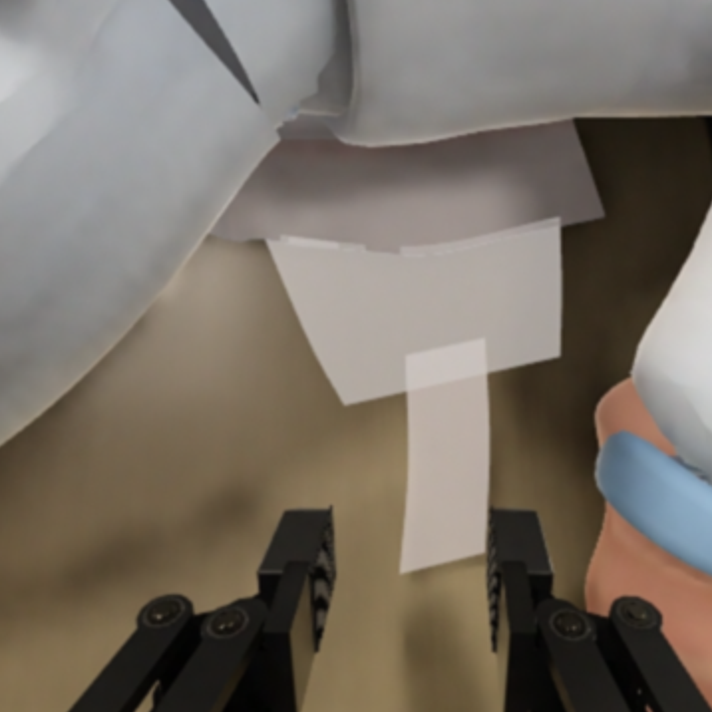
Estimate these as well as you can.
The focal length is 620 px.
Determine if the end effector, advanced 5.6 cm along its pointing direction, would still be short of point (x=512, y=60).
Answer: No
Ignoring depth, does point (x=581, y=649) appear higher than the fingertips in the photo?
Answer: No
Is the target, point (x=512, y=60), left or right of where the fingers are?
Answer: Right
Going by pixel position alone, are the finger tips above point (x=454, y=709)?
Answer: Yes
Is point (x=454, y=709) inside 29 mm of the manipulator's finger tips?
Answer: No
